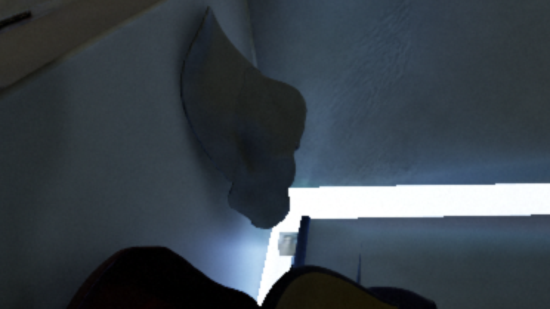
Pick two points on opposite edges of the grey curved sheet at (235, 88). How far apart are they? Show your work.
True span ≈ 19.0 cm
Opposite edges: (202, 21), (289, 198)
Apparent span = √((289 − 202)² + (198 − 21)²) = 197 px
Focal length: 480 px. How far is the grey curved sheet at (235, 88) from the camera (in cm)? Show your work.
Distance from the camera = focal length × true span / apparent span = 480 × 19.0 / 197 = 46.3 cm
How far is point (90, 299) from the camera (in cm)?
24.2
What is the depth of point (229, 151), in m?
0.450
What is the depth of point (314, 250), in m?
0.735
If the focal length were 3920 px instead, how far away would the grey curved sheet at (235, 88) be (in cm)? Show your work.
Distance from the camera = focal length × true span / apparent span = 3920 × 19.0 / 197 = 378.1 cm
